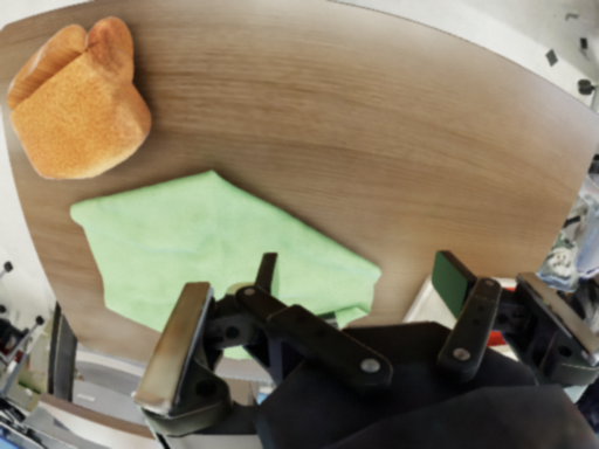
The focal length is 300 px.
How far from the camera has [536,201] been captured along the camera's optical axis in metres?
0.25

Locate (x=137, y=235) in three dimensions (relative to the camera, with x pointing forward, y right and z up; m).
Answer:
(0.249, -0.148, -0.010)

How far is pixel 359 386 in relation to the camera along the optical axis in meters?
0.06

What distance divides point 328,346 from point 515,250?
12.47 inches

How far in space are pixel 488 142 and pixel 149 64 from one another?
279mm

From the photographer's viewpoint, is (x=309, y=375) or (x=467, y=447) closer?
(x=467, y=447)

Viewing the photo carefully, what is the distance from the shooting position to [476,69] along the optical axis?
0.19 m

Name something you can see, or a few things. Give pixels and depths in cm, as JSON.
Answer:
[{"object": "orange brown toy", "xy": [78, 76], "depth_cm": 13.0}]

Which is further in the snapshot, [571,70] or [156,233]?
[571,70]

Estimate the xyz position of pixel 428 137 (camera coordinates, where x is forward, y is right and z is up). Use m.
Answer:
(0.217, 0.102, 0.069)

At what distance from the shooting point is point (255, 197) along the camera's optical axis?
0.777 feet

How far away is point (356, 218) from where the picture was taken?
0.836 feet

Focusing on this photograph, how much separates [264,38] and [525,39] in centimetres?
109.1

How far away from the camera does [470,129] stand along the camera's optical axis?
0.698 feet

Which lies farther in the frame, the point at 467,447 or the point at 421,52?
the point at 421,52

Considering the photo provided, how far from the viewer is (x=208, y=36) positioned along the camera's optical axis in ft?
0.57

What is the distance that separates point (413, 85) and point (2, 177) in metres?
1.64

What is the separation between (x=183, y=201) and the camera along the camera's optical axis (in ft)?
0.75
